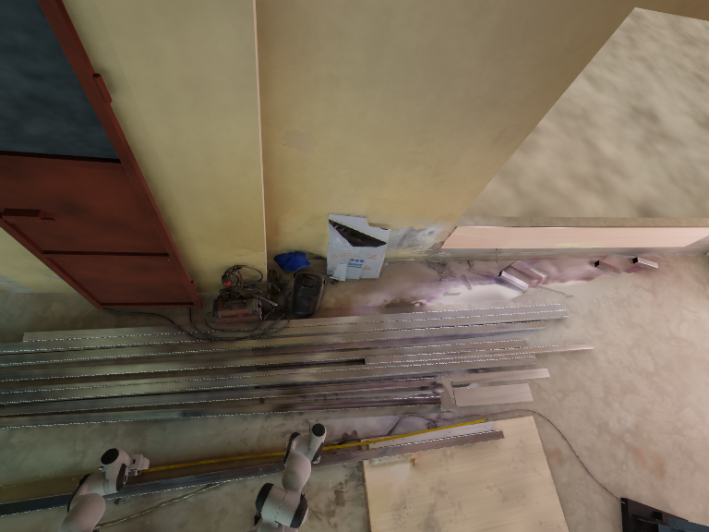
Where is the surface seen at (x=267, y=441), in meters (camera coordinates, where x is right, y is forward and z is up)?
(-0.509, 2.059, -1.026)

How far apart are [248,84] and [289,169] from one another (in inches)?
27.43

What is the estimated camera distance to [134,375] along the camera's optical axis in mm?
2071

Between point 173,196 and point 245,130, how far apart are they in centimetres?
48.4

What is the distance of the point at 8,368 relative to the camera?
1.963m

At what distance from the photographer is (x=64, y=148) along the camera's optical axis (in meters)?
1.125

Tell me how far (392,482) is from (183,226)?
6.020ft

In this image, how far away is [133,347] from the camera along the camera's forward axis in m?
2.088

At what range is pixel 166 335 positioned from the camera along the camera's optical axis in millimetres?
2152

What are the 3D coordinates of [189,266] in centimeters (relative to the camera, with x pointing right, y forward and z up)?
(-93.6, 200.6, -0.3)

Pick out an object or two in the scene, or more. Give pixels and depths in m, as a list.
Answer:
- yellow measuring tape [136,474]: 1.834 m
- small flat rectangular plate [449,394]: 2.391 m
- steel tube [155,414]: 1.964 m

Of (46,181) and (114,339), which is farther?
(114,339)

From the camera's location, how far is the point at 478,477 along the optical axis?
7.182 ft

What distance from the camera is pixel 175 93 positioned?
1028mm

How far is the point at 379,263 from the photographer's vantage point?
2531 millimetres

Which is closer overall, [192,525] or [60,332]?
[192,525]

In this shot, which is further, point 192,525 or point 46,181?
point 192,525

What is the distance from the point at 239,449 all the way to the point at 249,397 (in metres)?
0.278
